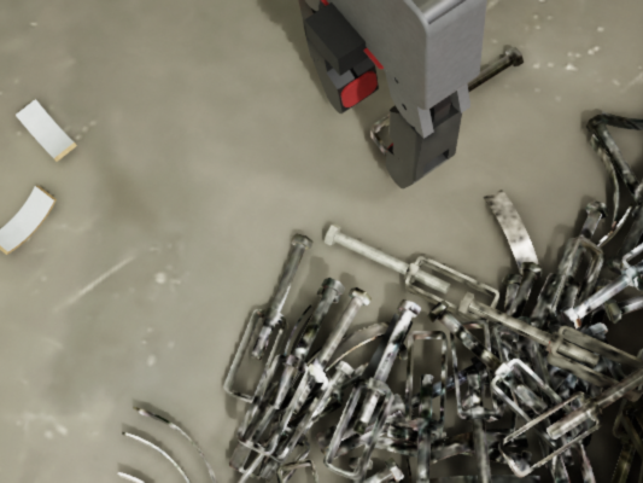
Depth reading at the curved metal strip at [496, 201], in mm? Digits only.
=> 980
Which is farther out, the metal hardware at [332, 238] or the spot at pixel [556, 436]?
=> metal hardware at [332, 238]
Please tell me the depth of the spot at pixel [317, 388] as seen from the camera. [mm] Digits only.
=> 917
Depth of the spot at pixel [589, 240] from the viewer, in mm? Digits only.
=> 935
